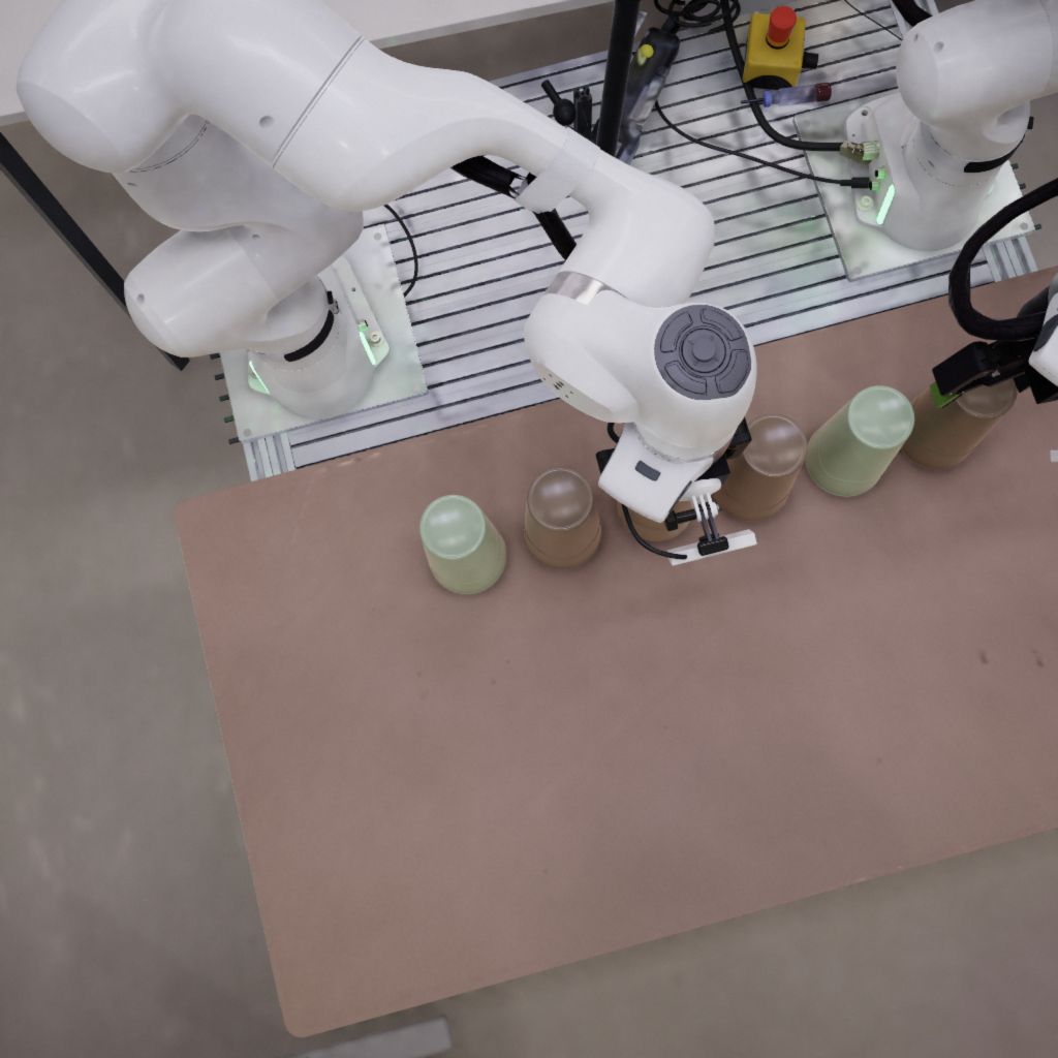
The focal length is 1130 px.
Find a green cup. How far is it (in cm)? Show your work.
Pixel: (884, 411)
Opposite edges: (834, 414), (887, 466)
Size in pixels = sqrt((887 - 834)**2 + (466 - 414)**2) = 74 px
Real size ~ 8.0 cm
Depth = focal length * real size / size in pixels = 1130 * 8.0 / 74 = 122.2 cm
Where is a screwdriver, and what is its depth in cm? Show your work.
Pixel: (809, 95)
Opposite edges: (742, 103), (831, 90)
Size in pixels = sqrt((831 - 742)**2 + (103 - 90)**2) = 90 px
Real size ~ 11.8 cm
Depth = focal length * real size / size in pixels = 1130 * 11.8 / 90 = 148.2 cm
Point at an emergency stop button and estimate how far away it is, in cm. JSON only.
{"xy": [776, 33], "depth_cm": 145.5}
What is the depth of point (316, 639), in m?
1.273
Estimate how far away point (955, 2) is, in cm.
239.1
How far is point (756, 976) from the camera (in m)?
2.015
